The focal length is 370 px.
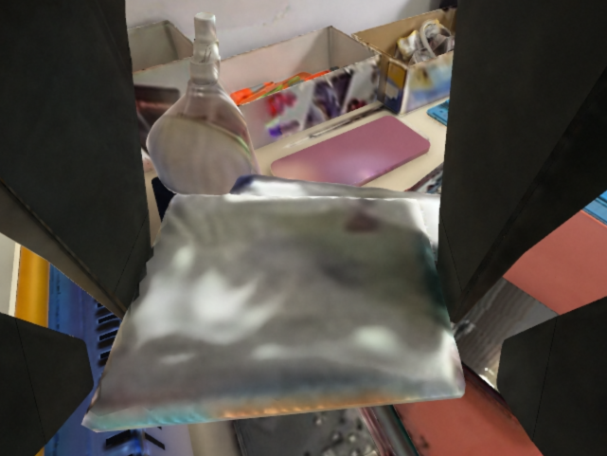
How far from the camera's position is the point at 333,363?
7.5 cm

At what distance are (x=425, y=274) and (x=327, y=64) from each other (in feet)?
1.491

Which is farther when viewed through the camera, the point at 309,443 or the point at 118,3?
the point at 309,443

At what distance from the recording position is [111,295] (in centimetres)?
8.0

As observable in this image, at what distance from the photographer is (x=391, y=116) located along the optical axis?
405 mm

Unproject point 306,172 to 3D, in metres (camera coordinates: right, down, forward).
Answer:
(0.003, -0.053, 0.347)

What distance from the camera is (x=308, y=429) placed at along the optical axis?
18.5cm

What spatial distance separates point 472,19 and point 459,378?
76mm

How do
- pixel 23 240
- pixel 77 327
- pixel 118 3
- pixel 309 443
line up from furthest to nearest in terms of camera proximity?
pixel 309 443 > pixel 77 327 > pixel 118 3 > pixel 23 240

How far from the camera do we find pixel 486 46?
70mm

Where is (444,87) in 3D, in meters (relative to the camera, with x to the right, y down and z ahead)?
(0.168, -0.166, 0.428)

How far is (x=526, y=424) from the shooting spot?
0.210ft

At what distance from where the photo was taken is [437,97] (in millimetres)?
432

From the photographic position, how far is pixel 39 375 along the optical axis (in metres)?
0.066

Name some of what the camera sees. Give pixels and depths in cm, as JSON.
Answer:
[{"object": "silver battery pack", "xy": [324, 256], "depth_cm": 9.3}, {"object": "pinkish-mauve phone", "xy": [384, 154], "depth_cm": 36.1}]

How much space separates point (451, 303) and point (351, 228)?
0.032 meters

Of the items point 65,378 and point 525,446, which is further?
point 525,446

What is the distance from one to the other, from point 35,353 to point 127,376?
0.64 inches
